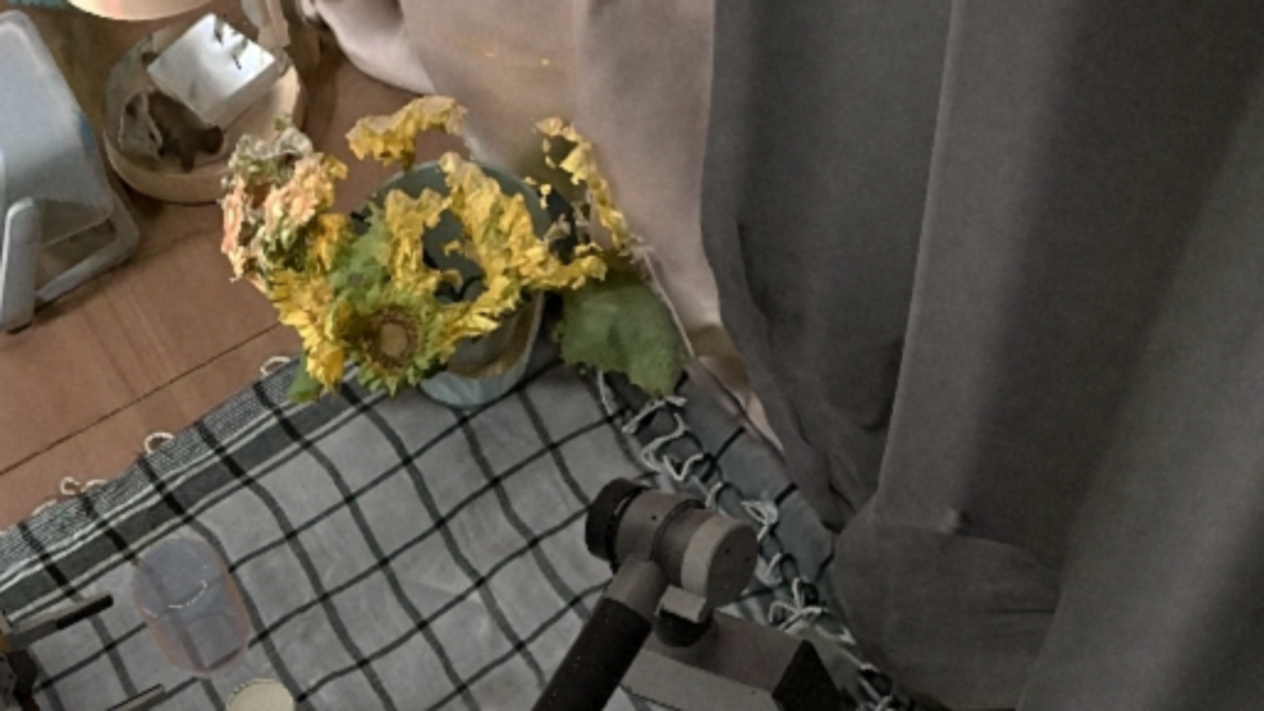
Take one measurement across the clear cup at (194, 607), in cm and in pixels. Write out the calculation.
Actual size ~ 6.8 cm
Edge pixels: (150, 630), (235, 587)
Size in pixels = sqrt((235 - 150)**2 + (630 - 587)**2) = 95 px
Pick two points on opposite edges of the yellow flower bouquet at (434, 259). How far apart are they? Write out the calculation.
Actual size ~ 29.9 cm
Edge pixels: (231, 259), (648, 259)
Size in pixels = 648 - 231 = 417 px
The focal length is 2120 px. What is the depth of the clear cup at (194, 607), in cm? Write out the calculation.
Distance = focal length * actual size / size in pixels = 2120 * 6.8 / 95 = 151.7 cm
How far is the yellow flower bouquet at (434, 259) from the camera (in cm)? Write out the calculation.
Distance = focal length * actual size / size in pixels = 2120 * 29.9 / 417 = 152.0 cm
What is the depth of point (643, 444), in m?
1.657
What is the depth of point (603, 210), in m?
1.472
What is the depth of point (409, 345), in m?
1.472
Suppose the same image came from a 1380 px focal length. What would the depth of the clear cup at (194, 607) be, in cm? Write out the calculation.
Distance = focal length * actual size / size in pixels = 1380 * 6.8 / 95 = 98.8 cm
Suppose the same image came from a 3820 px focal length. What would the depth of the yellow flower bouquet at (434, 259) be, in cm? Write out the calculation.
Distance = focal length * actual size / size in pixels = 3820 * 29.9 / 417 = 273.9 cm
